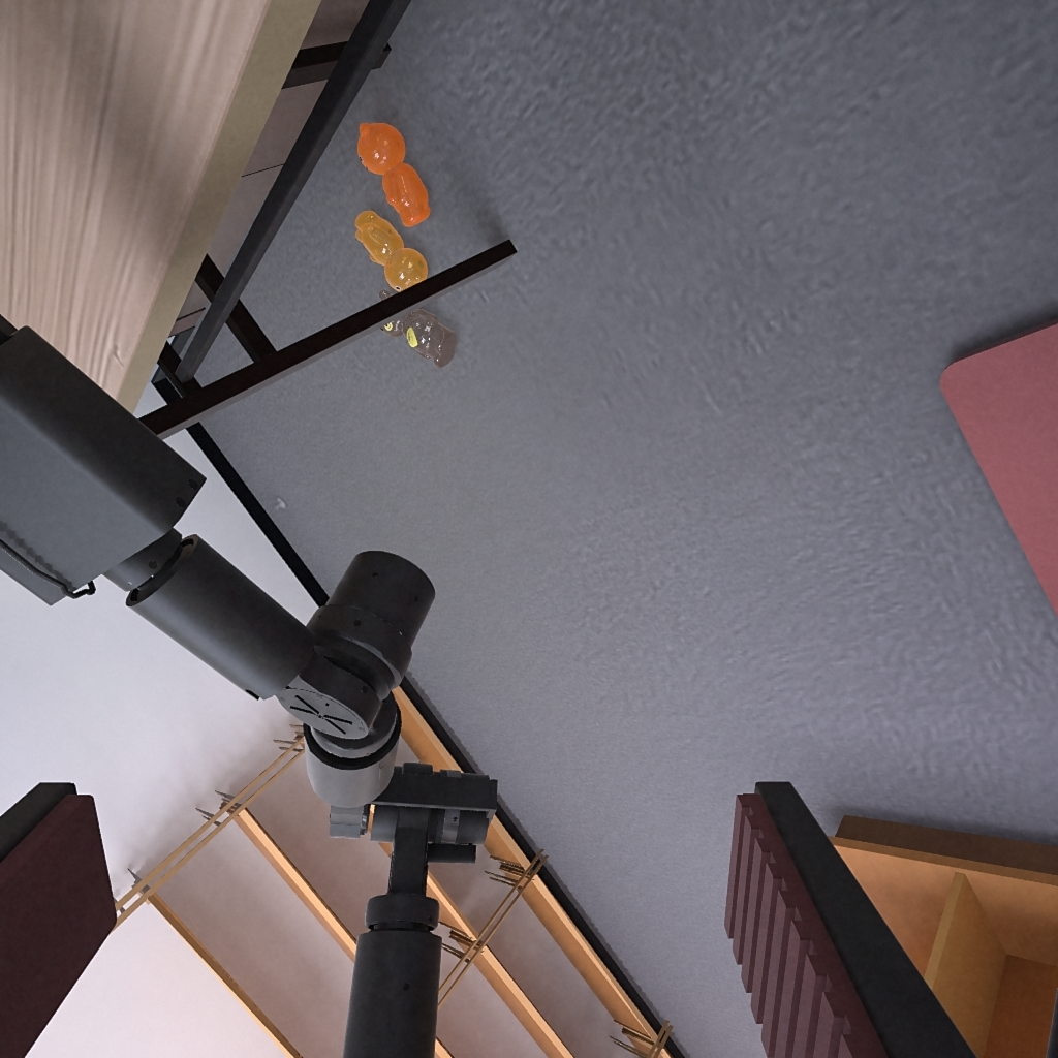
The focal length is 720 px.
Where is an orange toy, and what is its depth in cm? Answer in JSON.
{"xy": [410, 205], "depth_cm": 119.7}
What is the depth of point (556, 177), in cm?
106.7
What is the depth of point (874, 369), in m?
0.939
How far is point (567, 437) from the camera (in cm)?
135.2
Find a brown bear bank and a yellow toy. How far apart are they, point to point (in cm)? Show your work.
Brown bear bank: at (437, 341), depth ~ 133.3 cm
Yellow toy: at (386, 246), depth ~ 128.4 cm
Difference across the image ~ 17.9 cm
Depth difference = 133.3 - 128.4 = 4.9 cm
Total distance = sqrt(difference across the image**2 + depth difference**2) = sqrt(17.9**2 + 4.9**2) = 18.6 cm
